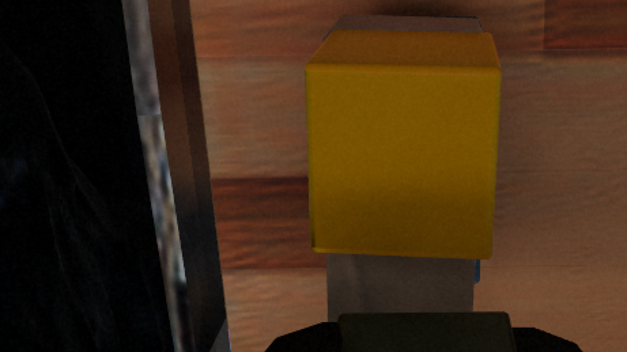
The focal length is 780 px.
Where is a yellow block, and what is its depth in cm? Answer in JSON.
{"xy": [370, 147], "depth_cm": 11.4}
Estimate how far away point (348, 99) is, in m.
0.112
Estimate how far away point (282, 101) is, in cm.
20.2
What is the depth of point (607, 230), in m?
0.213
